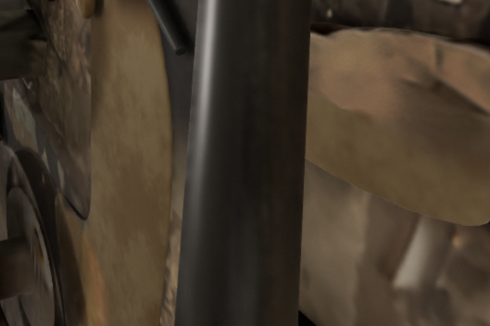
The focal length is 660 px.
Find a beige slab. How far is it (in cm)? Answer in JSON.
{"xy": [393, 142], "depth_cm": 27.2}
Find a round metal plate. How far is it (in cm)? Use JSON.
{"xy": [28, 259], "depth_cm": 90.6}
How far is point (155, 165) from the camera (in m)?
0.525
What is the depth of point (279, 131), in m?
0.073
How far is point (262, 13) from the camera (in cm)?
7.1
